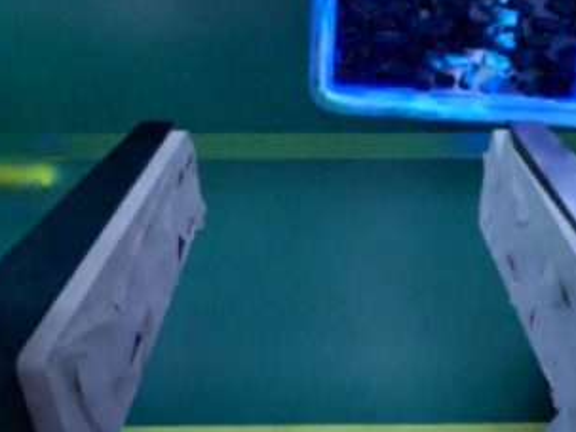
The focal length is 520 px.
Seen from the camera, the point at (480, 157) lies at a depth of 1026 millimeters.
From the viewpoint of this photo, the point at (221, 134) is 1066 millimeters away.
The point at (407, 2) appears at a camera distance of 645 millimeters.
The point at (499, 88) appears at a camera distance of 676 millimeters.
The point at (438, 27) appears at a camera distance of 664 millimeters.
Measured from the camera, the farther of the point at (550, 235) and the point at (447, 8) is the point at (447, 8).
